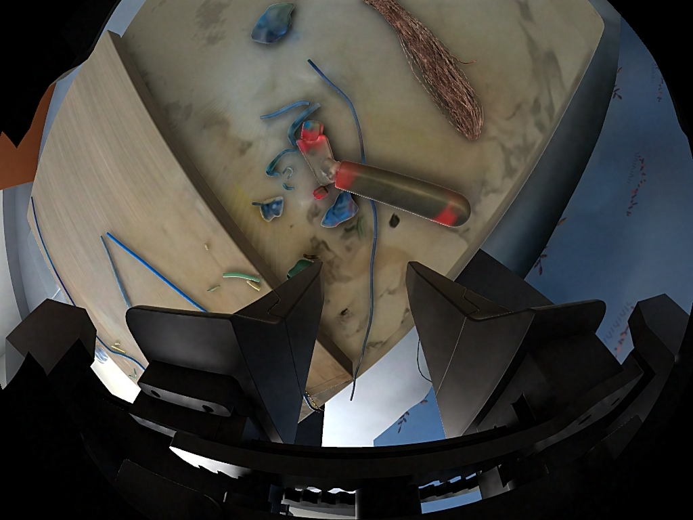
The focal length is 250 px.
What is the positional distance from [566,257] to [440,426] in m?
0.562

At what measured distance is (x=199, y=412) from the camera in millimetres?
38

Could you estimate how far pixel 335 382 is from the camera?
286 millimetres

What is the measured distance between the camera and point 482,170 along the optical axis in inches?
8.84

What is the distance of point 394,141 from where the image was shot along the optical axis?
8.56 inches

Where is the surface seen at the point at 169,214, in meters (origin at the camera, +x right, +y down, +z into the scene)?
(-0.181, -0.047, 0.212)

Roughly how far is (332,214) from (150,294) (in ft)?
0.800

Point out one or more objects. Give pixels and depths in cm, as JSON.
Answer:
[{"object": "long blue wire", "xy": [369, 323], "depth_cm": 28.2}, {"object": "blue scrap", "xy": [332, 217], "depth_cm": 23.2}]

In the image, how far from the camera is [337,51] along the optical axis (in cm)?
18.5

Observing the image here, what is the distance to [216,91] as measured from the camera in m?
0.195

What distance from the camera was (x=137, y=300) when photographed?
0.250 meters

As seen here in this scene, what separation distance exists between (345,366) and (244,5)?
431 millimetres

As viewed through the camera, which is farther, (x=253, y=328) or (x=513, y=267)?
(x=513, y=267)

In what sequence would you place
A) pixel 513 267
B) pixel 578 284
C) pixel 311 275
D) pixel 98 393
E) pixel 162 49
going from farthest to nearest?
1. pixel 513 267
2. pixel 578 284
3. pixel 162 49
4. pixel 311 275
5. pixel 98 393

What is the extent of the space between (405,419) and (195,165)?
2.954 feet

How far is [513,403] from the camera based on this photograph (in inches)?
1.53

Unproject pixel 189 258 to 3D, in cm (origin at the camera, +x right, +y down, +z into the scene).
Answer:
(-16.3, -0.2, 22.9)
